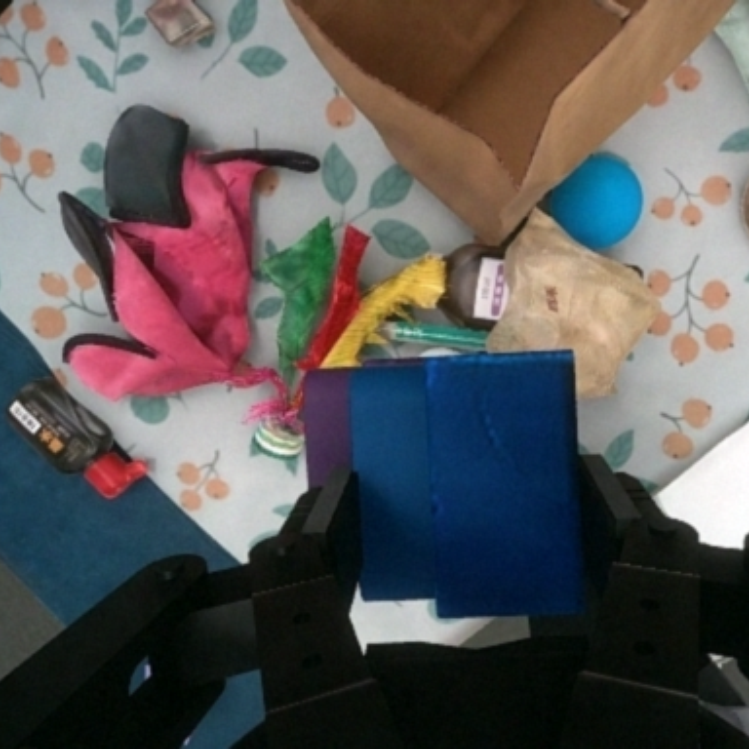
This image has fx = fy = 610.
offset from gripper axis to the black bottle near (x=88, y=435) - 11.3 inches left, 3.6 inches down
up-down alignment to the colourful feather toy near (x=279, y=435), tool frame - 3.4 inches down
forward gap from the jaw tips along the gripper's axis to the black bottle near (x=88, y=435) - 12.0 inches
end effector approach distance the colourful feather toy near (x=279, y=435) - 11.6 inches
